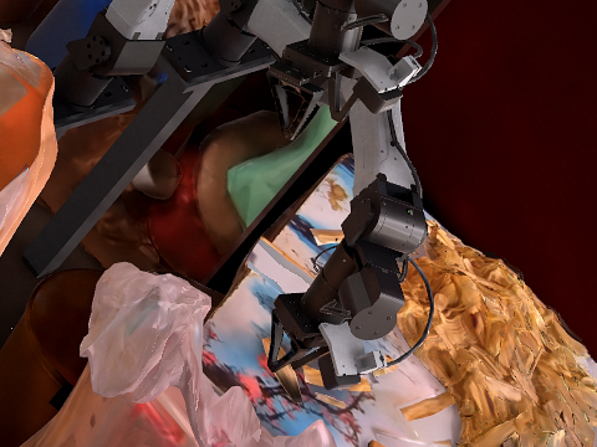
[INFO] the translucent plastic bag located at (x=132, y=327) depth estimate: 284cm
[INFO] closer to viewer the barrel-shaped strip located at (x=286, y=381) vs the point at (x=72, y=179): The barrel-shaped strip located at (x=286, y=381)
[INFO] the point at (x=243, y=20) z-depth: 319cm
[INFO] farther from camera (the point at (x=291, y=319) vs the point at (x=566, y=243)): The point at (x=566, y=243)
